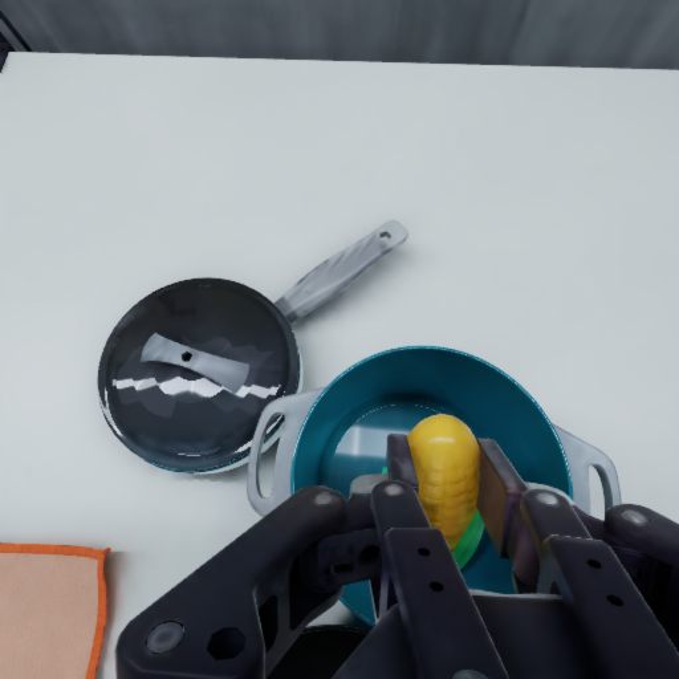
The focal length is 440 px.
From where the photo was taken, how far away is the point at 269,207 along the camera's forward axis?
0.322m

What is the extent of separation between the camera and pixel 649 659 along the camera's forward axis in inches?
2.51

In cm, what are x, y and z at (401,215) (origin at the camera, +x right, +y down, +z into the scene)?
(4.4, -8.9, 31.6)

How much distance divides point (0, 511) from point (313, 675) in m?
0.201

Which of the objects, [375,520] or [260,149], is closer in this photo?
[375,520]

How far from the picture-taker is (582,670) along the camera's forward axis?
0.225 feet

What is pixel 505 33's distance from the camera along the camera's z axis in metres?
0.439

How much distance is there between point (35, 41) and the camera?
544mm

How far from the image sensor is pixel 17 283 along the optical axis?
12.11 inches

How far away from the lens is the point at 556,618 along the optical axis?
7.8 cm

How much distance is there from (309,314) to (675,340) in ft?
0.766

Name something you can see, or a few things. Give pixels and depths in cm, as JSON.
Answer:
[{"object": "frying pan", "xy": [303, 299], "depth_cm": 27.1}]

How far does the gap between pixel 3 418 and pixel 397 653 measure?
30.1cm

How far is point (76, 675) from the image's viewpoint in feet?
0.746

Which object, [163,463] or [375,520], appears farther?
[163,463]

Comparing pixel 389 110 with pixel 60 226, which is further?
pixel 389 110

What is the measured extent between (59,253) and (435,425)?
299 millimetres

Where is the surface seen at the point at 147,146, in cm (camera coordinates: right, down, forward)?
(-14.9, -15.0, 34.3)
